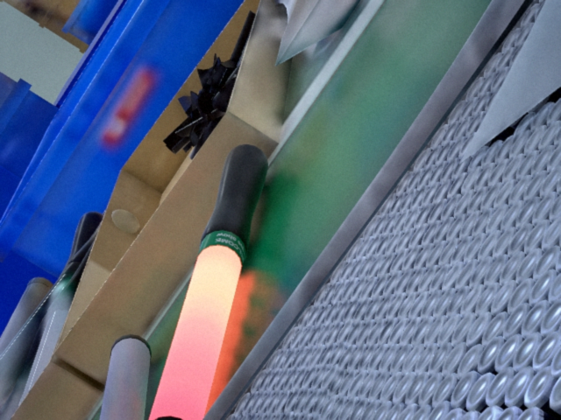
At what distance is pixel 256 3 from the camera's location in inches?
58.09

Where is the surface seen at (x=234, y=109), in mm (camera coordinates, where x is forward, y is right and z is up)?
(1075, -33, 71)

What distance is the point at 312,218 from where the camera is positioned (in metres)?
0.84

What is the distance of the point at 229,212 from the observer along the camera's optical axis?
0.96 metres

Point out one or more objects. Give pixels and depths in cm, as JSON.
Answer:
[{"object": "lit wand", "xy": [201, 342], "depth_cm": 83.1}]

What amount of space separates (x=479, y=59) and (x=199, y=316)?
15.00 inches

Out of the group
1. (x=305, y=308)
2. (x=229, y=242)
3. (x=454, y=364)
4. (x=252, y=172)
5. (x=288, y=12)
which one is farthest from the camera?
(x=288, y=12)

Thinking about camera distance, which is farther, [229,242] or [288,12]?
[288,12]

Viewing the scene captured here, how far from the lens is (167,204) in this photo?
3.590ft

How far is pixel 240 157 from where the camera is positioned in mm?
1030

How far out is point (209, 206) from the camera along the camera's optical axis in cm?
109.4

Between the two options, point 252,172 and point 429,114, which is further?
point 252,172

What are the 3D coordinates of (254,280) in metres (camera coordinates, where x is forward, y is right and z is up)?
(0.889, -0.015, -0.041)

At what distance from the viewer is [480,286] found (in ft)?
1.26

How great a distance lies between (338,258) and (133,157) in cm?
98.2

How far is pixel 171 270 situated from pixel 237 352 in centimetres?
29.9

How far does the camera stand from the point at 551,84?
411 millimetres

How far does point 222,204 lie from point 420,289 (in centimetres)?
55.2
